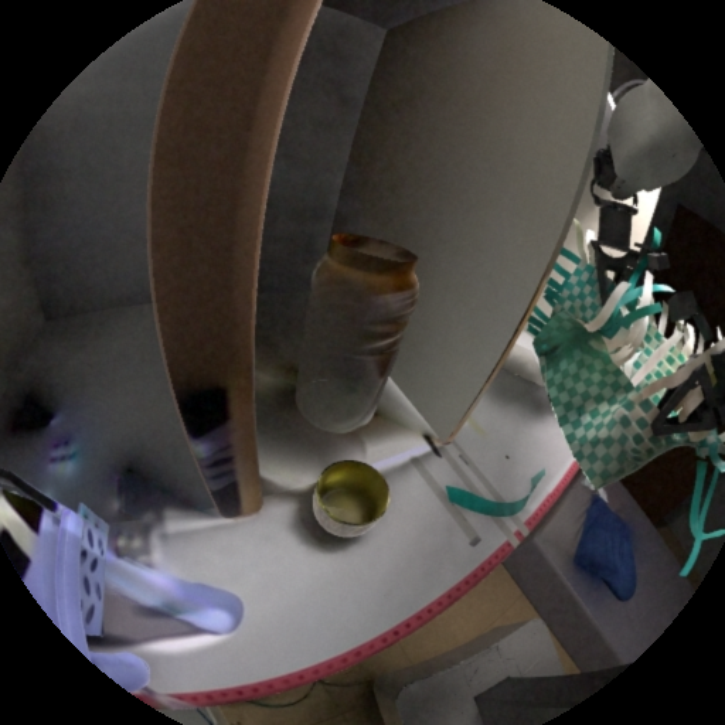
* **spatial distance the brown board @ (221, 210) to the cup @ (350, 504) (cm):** 21
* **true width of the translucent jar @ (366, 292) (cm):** 8
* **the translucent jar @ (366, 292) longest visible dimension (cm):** 18
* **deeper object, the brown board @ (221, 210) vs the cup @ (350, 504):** cup
